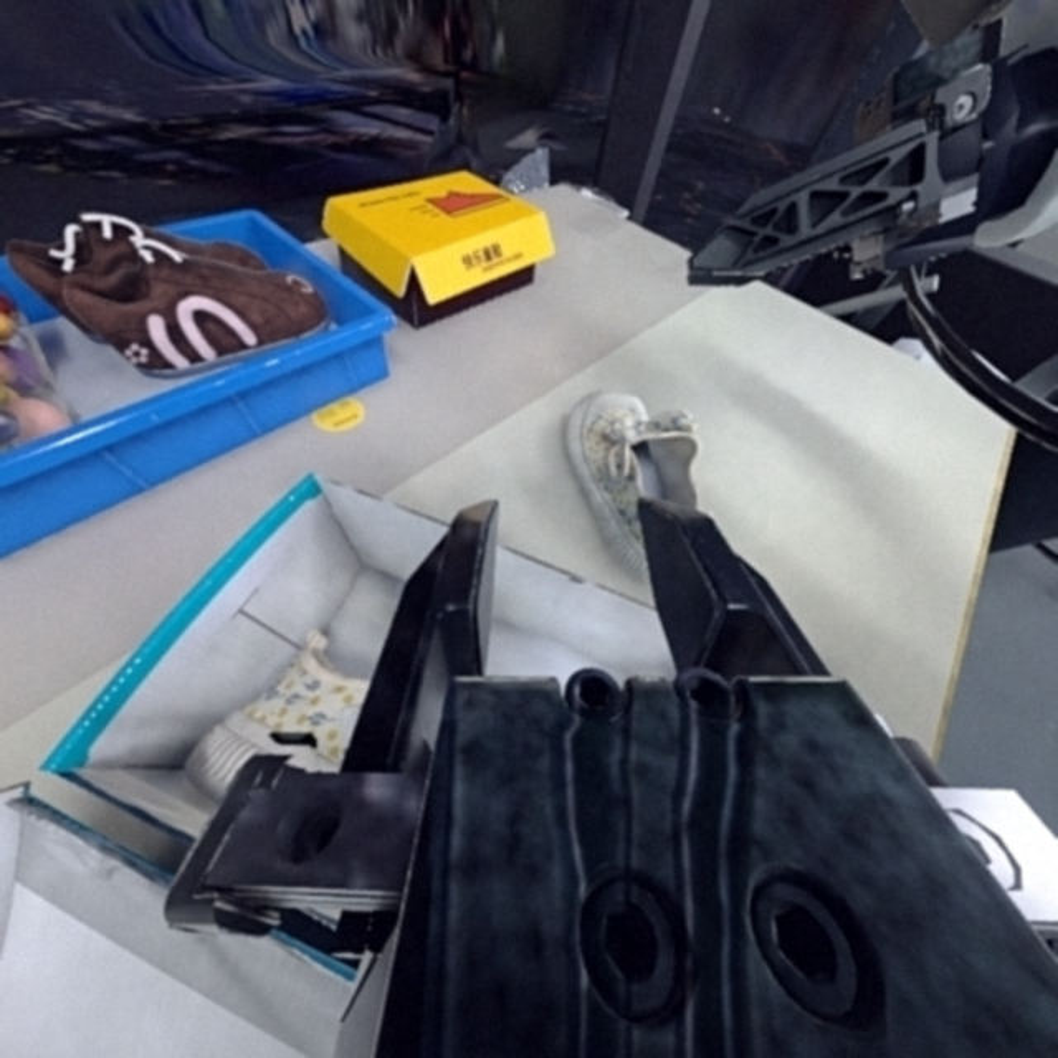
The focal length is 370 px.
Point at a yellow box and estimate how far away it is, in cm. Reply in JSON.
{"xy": [437, 257], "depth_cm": 36.8}
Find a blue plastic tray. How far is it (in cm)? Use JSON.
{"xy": [171, 440], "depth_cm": 26.4}
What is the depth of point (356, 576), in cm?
25.2
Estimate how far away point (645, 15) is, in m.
0.950
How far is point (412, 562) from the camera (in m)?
0.227
